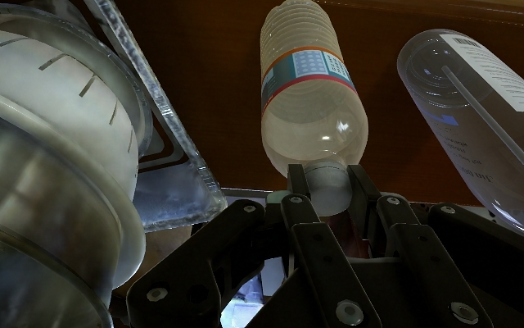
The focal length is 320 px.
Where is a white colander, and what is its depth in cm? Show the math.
Position in the image: (79, 130)
Edge pixels: (10, 32), (145, 241)
Size in pixels = √((145 − 10)² + (241 − 32)²) = 249 px
Physical size ≈ 18.2 cm
Distance from the camera = focal length × physical size / size in pixels = 320 × 18.2 / 249 = 23.4 cm
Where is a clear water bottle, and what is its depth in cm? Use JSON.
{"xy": [317, 86], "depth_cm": 17.5}
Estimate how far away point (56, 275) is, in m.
0.32
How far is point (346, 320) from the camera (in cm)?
6.8
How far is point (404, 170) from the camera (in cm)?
43.4
